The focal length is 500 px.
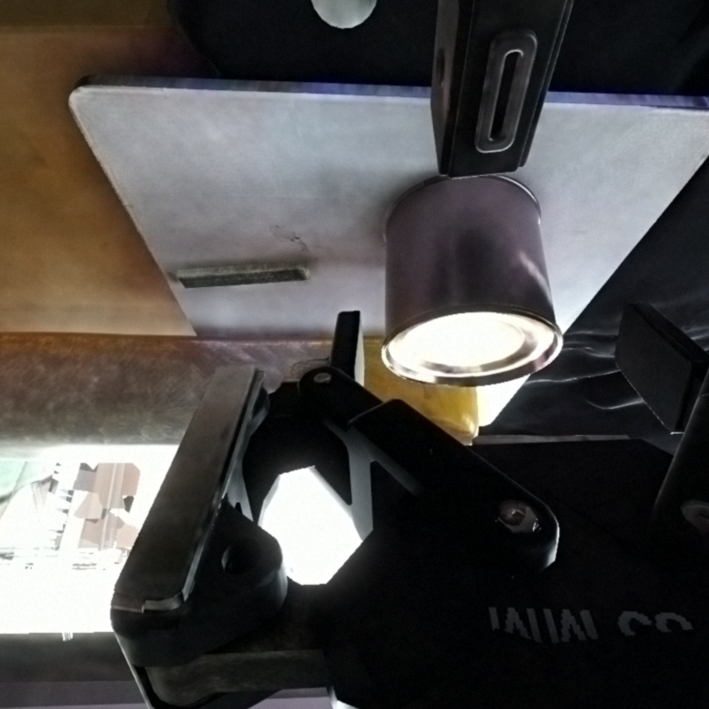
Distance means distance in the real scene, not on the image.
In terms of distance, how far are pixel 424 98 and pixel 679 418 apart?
109 mm

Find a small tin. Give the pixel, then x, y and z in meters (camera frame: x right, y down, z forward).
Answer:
[445,317], at (0.028, -0.012, 0.150)

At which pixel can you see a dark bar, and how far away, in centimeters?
(296, 271), 21.1 centimeters

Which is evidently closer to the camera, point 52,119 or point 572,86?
point 572,86

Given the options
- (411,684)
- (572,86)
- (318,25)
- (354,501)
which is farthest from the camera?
(572,86)

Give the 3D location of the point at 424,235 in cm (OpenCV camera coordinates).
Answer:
(2.3, -3.9, 15.8)

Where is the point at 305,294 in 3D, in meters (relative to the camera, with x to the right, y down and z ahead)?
(-0.023, -0.029, 0.235)

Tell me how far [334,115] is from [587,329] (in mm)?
195

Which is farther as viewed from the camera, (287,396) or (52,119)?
(52,119)

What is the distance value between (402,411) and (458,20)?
0.066m

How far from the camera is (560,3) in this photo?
0.219 feet

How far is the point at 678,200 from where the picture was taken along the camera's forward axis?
0.196m

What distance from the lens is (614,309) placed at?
0.257 meters

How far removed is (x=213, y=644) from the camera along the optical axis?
71 millimetres

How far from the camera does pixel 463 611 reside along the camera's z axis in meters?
0.067

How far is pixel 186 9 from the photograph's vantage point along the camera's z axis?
0.126m

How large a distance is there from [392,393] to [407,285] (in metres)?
0.099

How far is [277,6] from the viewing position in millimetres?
123

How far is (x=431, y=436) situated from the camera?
0.292 feet
